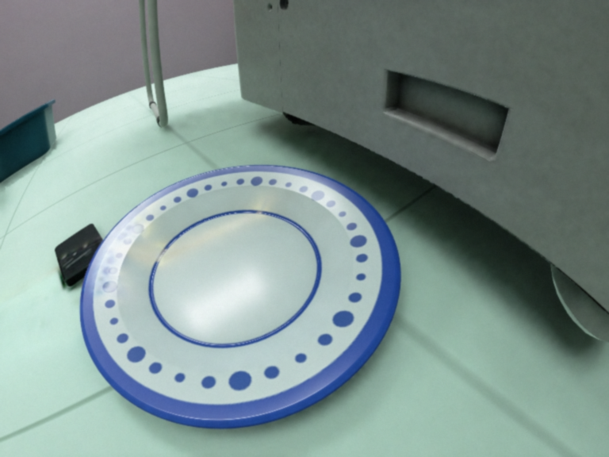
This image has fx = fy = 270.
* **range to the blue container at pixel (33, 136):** 38.7 cm
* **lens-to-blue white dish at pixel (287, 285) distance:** 15.9 cm
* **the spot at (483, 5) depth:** 6.9 cm
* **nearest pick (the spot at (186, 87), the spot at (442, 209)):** The spot at (442, 209)
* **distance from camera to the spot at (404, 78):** 14.1 cm
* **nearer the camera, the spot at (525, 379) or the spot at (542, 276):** The spot at (525, 379)
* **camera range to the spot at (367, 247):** 15.9 cm
